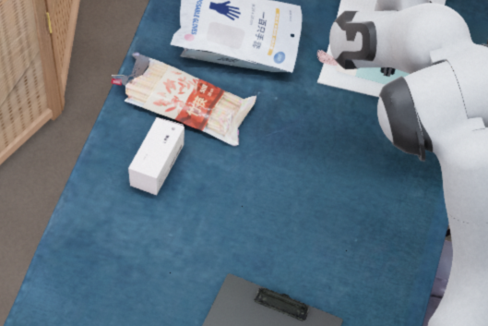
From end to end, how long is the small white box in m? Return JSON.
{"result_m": 0.14}
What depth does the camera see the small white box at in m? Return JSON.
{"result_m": 2.16}
